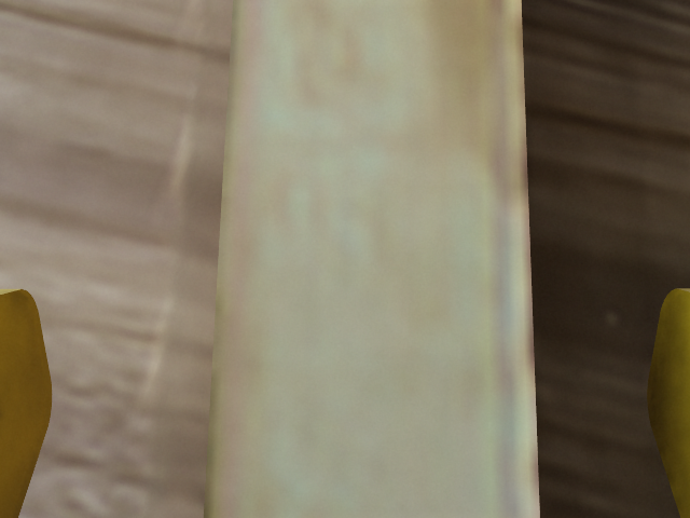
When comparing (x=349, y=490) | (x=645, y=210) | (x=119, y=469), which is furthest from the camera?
(x=645, y=210)

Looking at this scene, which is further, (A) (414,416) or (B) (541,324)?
(B) (541,324)

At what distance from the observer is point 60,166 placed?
17.6 cm

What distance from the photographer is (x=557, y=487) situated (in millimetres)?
161

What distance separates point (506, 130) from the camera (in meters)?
0.066

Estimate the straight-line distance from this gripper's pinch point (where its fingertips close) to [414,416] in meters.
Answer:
0.026

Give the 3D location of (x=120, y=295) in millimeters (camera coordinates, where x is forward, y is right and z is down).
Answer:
(168, -44, 7)

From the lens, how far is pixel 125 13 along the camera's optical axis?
0.187 meters

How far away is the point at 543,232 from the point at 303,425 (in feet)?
0.404

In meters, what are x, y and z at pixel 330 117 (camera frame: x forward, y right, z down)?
(0.070, -0.001, -0.011)

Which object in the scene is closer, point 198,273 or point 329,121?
point 329,121

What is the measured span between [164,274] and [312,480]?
0.114m

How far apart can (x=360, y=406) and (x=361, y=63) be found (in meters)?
0.028

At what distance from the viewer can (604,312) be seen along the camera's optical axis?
17.2cm

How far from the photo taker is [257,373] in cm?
6.4

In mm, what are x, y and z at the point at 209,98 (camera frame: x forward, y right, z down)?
(182, -28, -34)

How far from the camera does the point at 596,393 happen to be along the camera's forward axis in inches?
6.57

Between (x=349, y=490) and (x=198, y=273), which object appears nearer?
(x=349, y=490)

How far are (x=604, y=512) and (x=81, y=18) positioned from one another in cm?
14.6

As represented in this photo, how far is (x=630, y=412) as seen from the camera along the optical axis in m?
0.166

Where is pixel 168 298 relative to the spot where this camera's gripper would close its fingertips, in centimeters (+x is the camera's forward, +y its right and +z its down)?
(8.2, -3.5, -0.1)

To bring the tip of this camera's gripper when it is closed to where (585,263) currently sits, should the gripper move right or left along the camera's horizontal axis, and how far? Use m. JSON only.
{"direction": "right", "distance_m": 0.048}

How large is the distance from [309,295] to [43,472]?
0.112m

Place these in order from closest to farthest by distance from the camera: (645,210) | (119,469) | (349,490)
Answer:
(349,490)
(119,469)
(645,210)

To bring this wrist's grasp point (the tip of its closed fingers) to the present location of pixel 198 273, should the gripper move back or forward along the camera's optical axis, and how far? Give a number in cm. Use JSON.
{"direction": "forward", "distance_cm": 8.4}

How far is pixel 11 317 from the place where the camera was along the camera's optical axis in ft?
0.259
